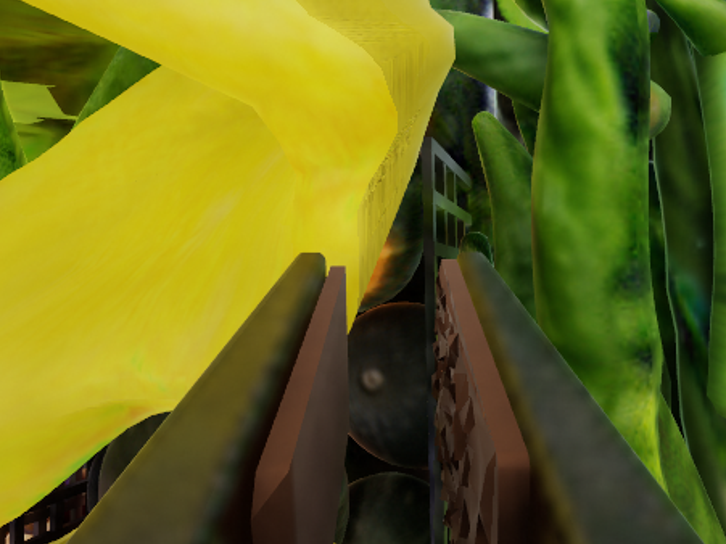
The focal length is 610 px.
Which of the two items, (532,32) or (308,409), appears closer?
(308,409)

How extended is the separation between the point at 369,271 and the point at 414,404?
0.197 m

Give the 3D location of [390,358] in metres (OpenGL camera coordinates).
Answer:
(0.014, -0.043, -0.301)

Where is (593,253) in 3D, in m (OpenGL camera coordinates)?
(0.066, 0.005, -0.173)

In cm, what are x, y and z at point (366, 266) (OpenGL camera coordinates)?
(0.1, 0.1, -10.6)

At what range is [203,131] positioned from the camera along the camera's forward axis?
202 mm

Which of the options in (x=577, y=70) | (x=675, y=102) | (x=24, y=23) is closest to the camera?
(x=577, y=70)

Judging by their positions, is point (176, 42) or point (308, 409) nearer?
point (308, 409)

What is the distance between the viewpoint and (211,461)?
36 millimetres

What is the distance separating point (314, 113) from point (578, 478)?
8.1cm

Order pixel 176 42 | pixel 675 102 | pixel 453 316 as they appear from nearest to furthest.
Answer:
pixel 453 316
pixel 176 42
pixel 675 102

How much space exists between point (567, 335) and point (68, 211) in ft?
0.474

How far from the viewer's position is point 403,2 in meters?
0.146

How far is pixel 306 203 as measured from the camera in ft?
0.359

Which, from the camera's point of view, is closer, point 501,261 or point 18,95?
point 501,261

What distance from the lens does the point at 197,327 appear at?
12.4 cm

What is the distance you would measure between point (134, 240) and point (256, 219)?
0.041m

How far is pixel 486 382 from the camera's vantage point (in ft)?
0.153

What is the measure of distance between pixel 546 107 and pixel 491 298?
14.2 centimetres

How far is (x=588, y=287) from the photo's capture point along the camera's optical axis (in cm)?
17.3

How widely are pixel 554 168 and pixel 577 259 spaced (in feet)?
0.094

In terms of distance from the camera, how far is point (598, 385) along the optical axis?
172 millimetres

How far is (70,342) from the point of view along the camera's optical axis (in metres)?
0.128
